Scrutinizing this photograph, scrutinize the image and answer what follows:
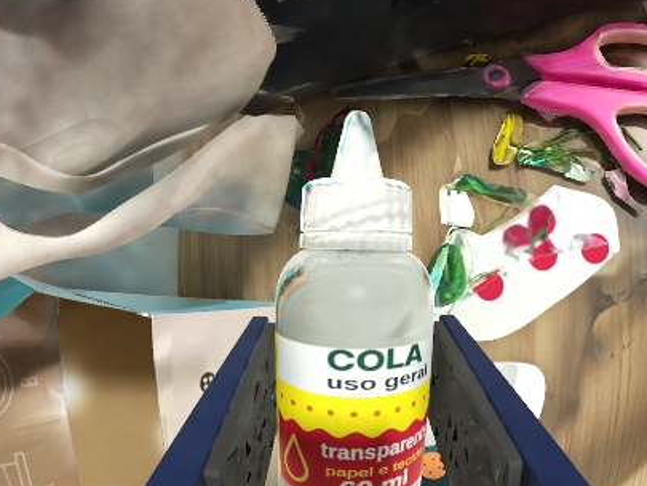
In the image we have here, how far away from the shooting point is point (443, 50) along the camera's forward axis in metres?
0.168

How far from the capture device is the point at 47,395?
16.6cm

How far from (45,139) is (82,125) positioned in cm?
1.1

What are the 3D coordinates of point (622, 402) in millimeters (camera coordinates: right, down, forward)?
(125, 70, 123)

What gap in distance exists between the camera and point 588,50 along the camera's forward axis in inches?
4.82

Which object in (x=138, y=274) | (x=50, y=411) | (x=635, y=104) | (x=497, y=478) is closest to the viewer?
(x=497, y=478)

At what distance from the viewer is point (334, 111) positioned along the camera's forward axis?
19.7 centimetres

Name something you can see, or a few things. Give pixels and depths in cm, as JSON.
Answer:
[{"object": "pink scissors", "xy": [604, 88], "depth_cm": 12.1}, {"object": "green scrap", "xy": [559, 163], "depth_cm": 13.9}, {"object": "clear glue bottle", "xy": [355, 427], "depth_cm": 7.2}]

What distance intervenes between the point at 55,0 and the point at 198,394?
0.471 feet

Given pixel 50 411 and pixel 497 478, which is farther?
pixel 50 411

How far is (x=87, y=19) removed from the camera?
9.3cm

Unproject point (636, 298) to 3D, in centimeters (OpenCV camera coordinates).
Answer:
(12.7, 2.5, 12.3)

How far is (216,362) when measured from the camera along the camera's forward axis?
5.44 inches

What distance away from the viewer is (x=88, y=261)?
20.0 centimetres

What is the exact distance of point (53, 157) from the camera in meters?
0.084

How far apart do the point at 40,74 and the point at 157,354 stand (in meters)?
0.091

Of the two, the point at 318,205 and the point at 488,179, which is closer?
the point at 318,205

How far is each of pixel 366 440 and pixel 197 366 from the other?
0.257ft
